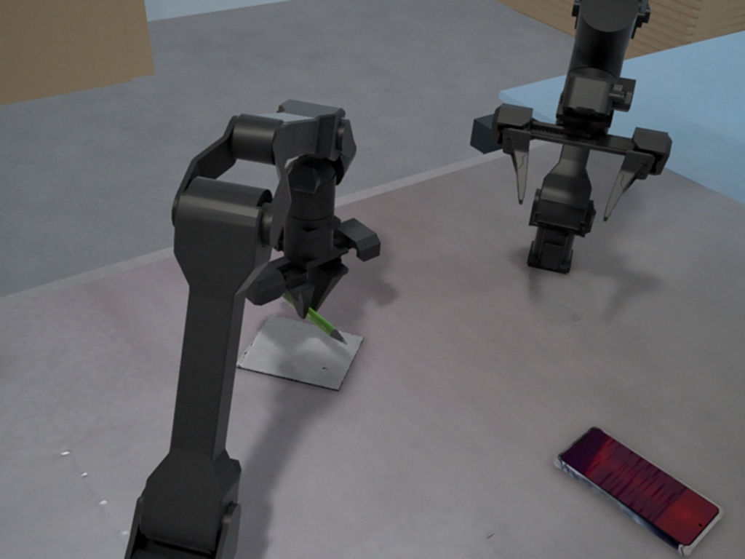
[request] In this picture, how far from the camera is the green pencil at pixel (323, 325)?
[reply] 1.040 m.
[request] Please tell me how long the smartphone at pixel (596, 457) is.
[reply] 0.167 m.
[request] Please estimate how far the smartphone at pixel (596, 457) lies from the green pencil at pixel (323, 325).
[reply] 0.352 m.
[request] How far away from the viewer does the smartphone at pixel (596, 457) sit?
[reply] 0.980 m.
